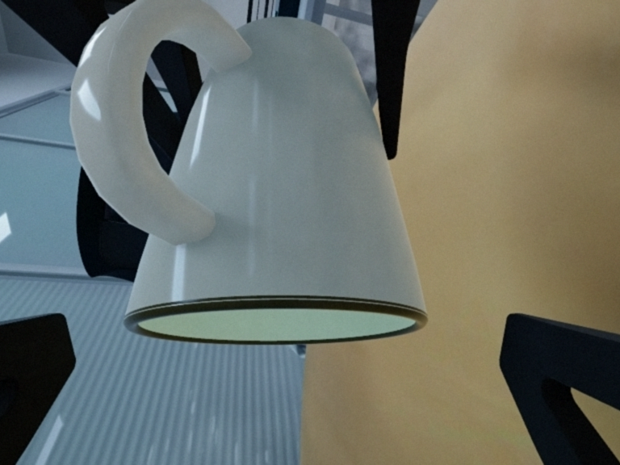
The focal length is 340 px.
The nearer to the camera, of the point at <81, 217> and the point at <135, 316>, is the point at <135, 316>.
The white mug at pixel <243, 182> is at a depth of 7.2 centimeters.
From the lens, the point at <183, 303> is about 6.3 centimeters away.
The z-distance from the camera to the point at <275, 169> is 7.3 centimeters.
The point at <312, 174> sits 7.4 centimeters from the camera.
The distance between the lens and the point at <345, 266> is 6.6 centimeters.
